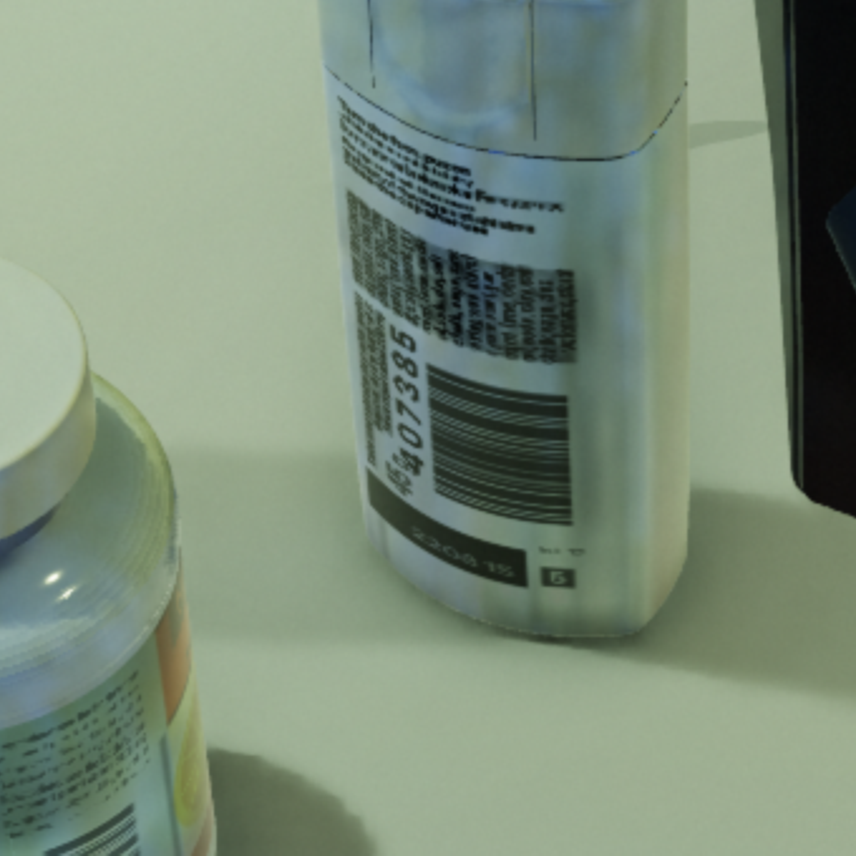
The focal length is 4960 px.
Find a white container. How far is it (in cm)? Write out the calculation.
Position in the image: (487, 343)
Edge pixels: (345, 349), (689, 349)
Size in pixels = 689 - 345 = 344 px
Actual size ~ 4.6 cm
Depth = focal length * actual size / size in pixels = 4960 * 4.6 / 344 = 66.3 cm
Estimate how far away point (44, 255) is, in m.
0.726
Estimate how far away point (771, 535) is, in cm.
68.1
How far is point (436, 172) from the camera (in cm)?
61.0
